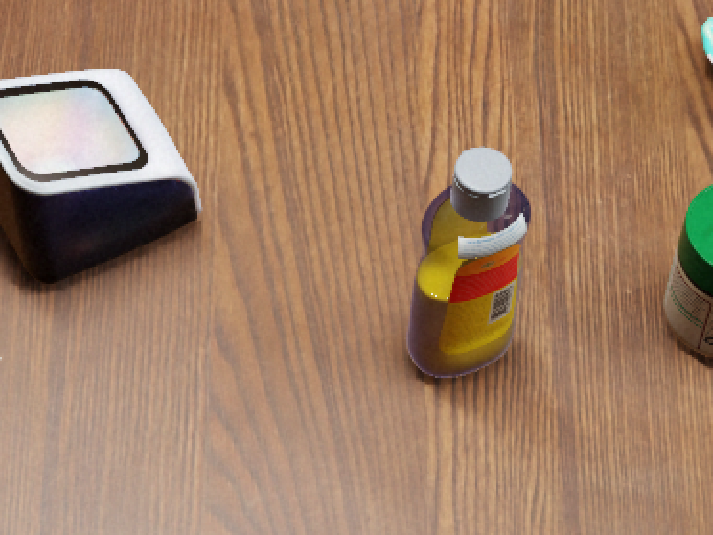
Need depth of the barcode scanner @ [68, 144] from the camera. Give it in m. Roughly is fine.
1.3
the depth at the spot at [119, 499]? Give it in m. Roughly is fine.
1.2
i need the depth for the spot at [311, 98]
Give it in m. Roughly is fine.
1.4
